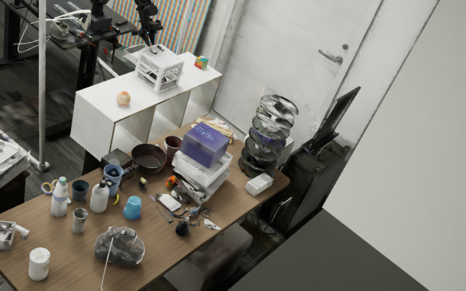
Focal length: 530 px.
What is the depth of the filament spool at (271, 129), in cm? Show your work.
True size: about 19.4 cm
Edge pixels: (252, 122), (288, 136)
Apparent size = sqrt((288 - 252)^2 + (136 - 122)^2) = 39 px
Distance from the camera = focal length * true size / apparent size = 530 * 19.4 / 39 = 263.6 cm
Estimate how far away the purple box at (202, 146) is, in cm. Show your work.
True size: about 18.7 cm
Edge pixels: (194, 160), (214, 128)
Apparent size = sqrt((214 - 194)^2 + (160 - 128)^2) = 38 px
Distance from the camera = focal length * true size / apparent size = 530 * 18.7 / 38 = 260.8 cm
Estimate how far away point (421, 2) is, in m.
2.95
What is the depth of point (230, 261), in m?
2.97
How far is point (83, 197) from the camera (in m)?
2.31
